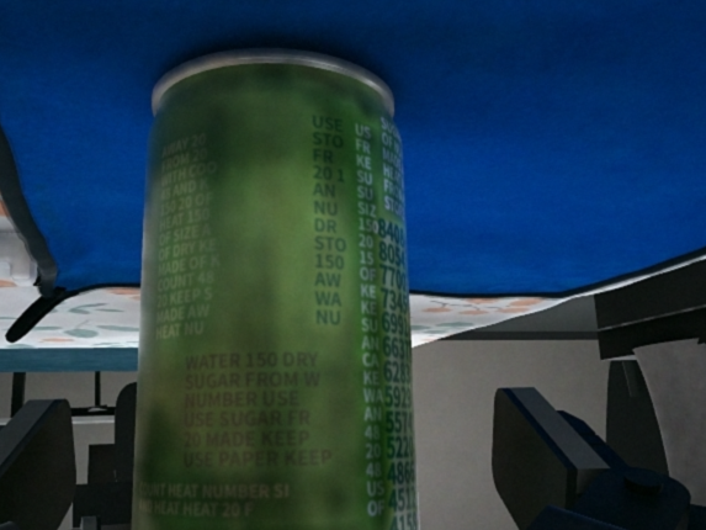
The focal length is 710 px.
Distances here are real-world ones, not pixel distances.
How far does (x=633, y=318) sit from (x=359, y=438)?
21.54 inches

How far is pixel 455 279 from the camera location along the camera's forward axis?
1.240 feet

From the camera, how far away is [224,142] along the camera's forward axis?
0.132 m

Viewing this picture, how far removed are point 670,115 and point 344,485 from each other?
12.2 cm

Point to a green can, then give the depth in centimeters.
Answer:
[255, 385], 12.1 centimeters

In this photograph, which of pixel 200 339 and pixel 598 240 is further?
pixel 598 240

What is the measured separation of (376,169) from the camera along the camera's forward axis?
14.0 centimetres

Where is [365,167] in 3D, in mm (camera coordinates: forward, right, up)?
(138, 2, 19)

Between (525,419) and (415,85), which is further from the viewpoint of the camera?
(415,85)

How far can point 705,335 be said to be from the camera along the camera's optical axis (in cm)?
55.5

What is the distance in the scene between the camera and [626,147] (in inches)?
7.50

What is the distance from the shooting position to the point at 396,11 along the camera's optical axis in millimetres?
131

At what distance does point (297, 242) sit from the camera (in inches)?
5.01

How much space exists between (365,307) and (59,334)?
488 millimetres

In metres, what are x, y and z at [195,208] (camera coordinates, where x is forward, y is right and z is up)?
(0.131, -0.029, 0.010)

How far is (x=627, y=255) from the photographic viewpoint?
331 mm

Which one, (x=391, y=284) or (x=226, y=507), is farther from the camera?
(x=391, y=284)

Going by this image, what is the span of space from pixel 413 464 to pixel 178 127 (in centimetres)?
8.0
